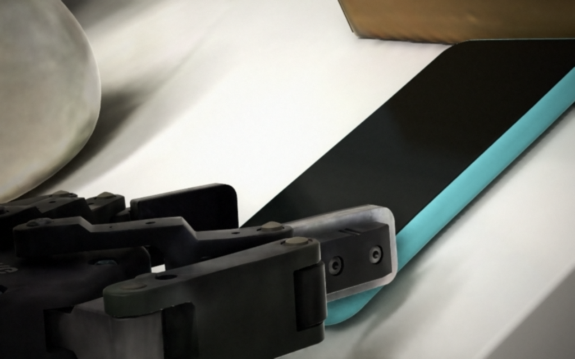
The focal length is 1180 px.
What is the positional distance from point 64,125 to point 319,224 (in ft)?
0.76

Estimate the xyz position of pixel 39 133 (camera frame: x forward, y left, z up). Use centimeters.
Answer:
(50.5, 10.6, 2.0)

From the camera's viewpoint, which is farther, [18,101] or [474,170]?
[18,101]

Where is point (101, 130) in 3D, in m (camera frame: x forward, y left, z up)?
(0.557, 0.088, 0.023)

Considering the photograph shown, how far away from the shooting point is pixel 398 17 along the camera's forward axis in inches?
18.80

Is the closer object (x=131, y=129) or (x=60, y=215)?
(x=60, y=215)

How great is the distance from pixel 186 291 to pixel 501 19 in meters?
0.22

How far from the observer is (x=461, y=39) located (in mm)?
455

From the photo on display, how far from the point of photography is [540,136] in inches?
14.72

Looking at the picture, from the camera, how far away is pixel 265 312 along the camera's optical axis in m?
0.27

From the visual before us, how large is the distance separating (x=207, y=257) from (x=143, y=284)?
45 mm

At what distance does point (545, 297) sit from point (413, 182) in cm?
7.0

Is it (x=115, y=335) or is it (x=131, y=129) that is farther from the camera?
(x=131, y=129)

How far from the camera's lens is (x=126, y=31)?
2.232 ft

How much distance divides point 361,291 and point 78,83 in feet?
0.76

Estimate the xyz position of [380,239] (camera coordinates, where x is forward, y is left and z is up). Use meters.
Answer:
(0.316, -0.025, -0.016)

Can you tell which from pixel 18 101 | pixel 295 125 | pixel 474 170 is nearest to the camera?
pixel 474 170

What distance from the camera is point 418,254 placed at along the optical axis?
347 millimetres

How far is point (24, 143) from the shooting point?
50.2 cm

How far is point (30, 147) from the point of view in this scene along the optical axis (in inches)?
19.86

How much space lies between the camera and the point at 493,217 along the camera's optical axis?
13.62 inches

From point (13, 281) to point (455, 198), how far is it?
13.9 centimetres

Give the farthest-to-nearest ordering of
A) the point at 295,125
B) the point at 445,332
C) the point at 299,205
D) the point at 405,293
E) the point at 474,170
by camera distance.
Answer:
the point at 295,125 > the point at 299,205 > the point at 474,170 > the point at 405,293 > the point at 445,332
